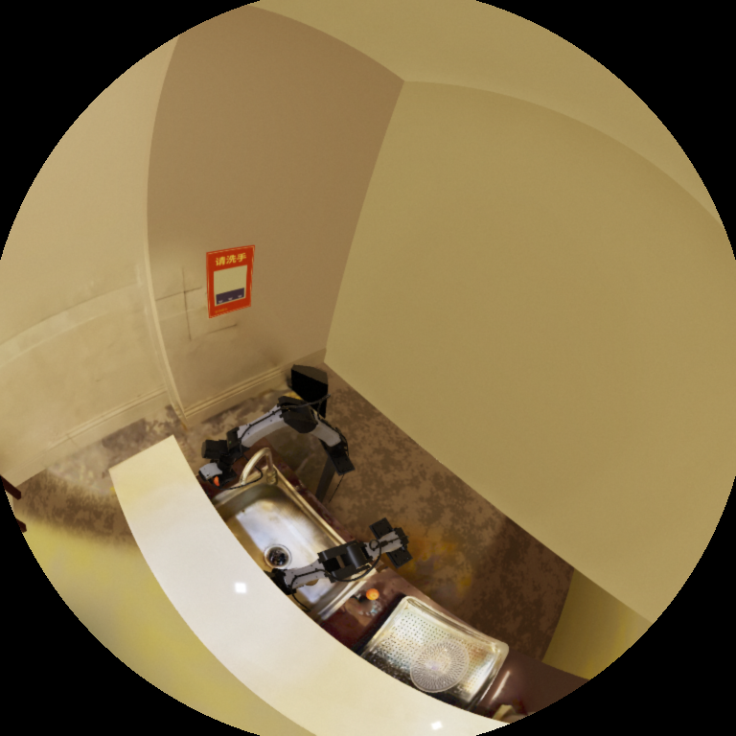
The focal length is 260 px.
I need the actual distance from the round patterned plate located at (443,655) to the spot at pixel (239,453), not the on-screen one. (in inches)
I'd say 42.0 in.
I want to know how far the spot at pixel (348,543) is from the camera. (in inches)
Close to 23.3 in.
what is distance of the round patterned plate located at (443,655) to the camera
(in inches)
It's 20.4 in away.
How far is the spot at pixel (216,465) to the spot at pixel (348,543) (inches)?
Straight line: 21.7 in.
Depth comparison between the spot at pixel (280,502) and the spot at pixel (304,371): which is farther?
The spot at pixel (304,371) is farther.
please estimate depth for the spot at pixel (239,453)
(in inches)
It's 29.7 in away.
